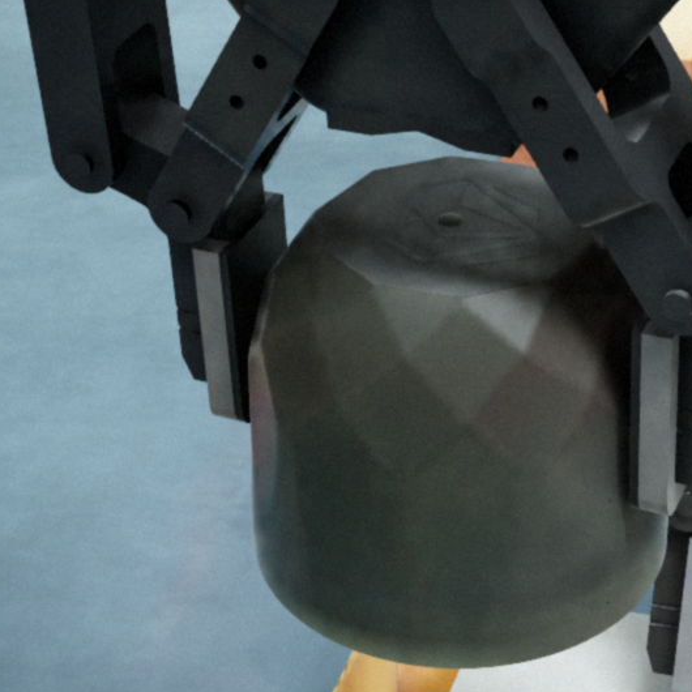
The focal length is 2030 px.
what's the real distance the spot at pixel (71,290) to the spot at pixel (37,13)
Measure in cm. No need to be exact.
37 cm.
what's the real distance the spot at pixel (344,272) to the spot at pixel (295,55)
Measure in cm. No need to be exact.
4 cm.
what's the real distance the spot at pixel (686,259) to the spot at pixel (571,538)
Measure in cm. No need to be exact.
6 cm.
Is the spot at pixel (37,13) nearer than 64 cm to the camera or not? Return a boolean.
True
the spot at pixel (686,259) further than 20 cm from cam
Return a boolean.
True
